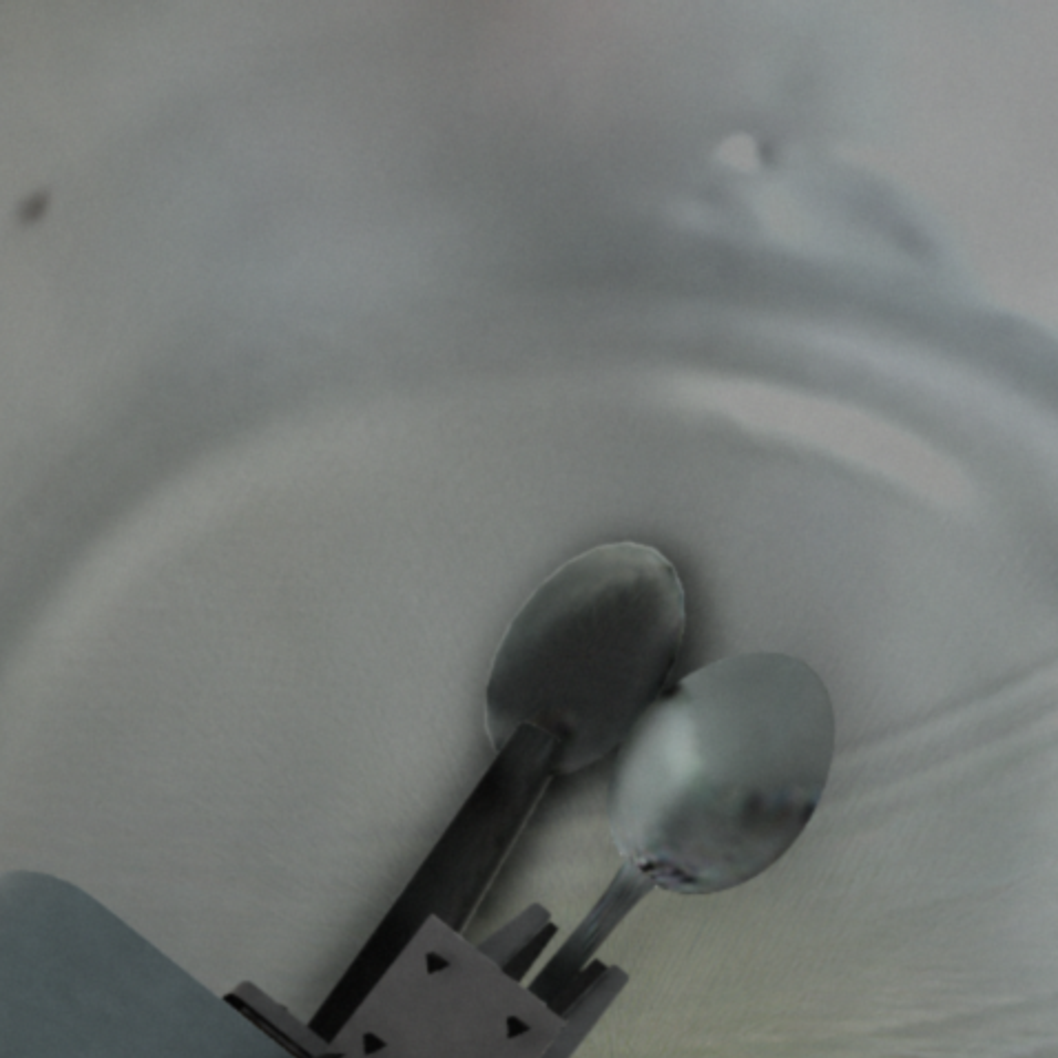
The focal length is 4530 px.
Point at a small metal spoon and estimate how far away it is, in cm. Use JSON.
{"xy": [700, 822], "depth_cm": 82.8}
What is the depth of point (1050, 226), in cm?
85.6
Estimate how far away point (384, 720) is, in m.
0.89
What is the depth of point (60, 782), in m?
0.89
